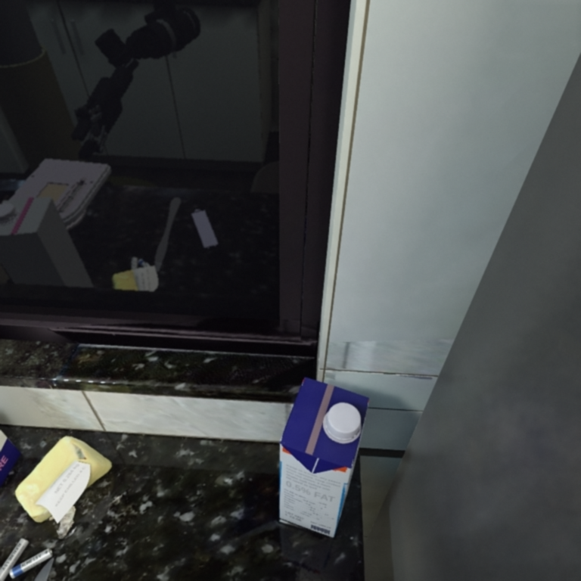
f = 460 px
distance from camera to the spot at pixel 393,540? Give it in cm. Answer in a sentence.
Answer:
The distance from the camera to the spot at pixel 393,540 is 60.6 cm.
distance from camera to the spot at pixel 265,309? Give it in cm. Answer in a sentence.
Answer:
The distance from the camera to the spot at pixel 265,309 is 55.5 cm.
distance from camera to the wrapped yellow block at 82,461? Give it in cm. Answer in a sentence.
Answer:
The distance from the camera to the wrapped yellow block at 82,461 is 57.5 cm.
distance from camera to the spot at pixel 358,60? Give it in cm. Answer in a sentence.
Answer:
The distance from the camera to the spot at pixel 358,60 is 27.6 cm.
distance from camera to the silver battery at 7,569? Give it in cm. Answer in a sentence.
Answer:
The distance from the camera to the silver battery at 7,569 is 52.6 cm.
